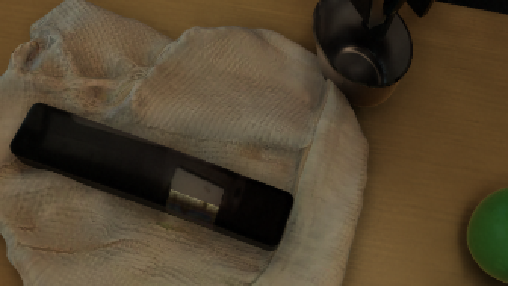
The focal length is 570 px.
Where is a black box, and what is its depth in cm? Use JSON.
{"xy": [262, 226], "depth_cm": 41.9}
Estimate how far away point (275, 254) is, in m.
0.445
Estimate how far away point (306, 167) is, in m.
0.453
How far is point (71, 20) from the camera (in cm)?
45.5
